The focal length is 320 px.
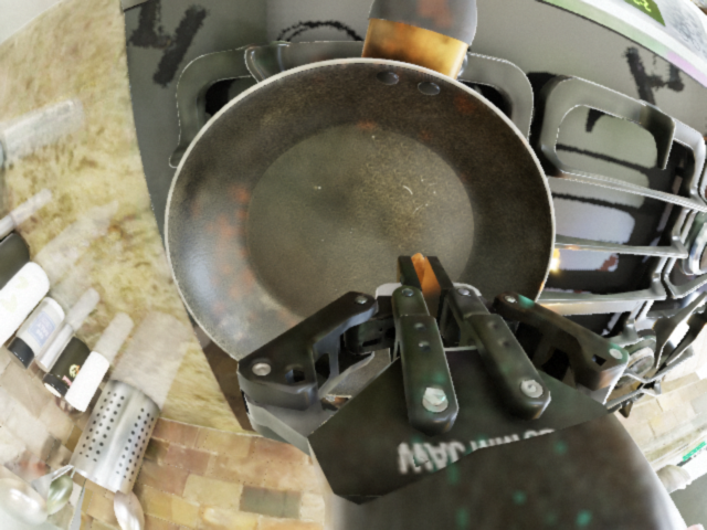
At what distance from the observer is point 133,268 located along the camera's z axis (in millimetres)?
279

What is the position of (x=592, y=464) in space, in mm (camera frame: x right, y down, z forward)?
(33, 27, 30)

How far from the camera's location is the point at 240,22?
0.159 m

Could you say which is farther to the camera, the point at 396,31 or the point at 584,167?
the point at 584,167

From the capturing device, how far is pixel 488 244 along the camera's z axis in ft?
0.581

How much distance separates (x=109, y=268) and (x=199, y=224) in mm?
220

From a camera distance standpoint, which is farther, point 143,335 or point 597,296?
point 143,335

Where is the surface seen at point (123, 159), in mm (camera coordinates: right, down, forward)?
(-194, -89, 212)

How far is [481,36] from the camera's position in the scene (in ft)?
0.531

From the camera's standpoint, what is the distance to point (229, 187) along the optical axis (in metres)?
0.157

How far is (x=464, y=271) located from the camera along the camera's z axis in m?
0.194

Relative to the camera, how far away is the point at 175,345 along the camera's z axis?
1.134ft

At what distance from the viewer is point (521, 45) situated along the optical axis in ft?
0.530

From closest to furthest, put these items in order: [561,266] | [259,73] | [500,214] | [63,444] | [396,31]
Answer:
[396,31], [259,73], [500,214], [561,266], [63,444]

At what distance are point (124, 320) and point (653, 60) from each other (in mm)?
615

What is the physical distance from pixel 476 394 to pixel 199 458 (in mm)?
546

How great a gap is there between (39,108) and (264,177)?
0.270m
